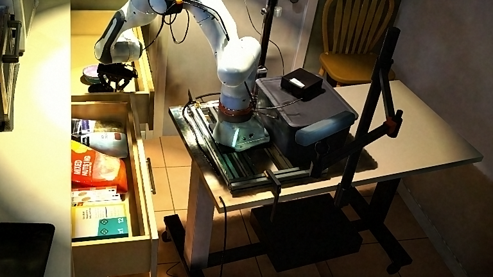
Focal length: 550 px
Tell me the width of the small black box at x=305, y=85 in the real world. ~0.14 m
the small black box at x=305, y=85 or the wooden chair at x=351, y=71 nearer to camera the small black box
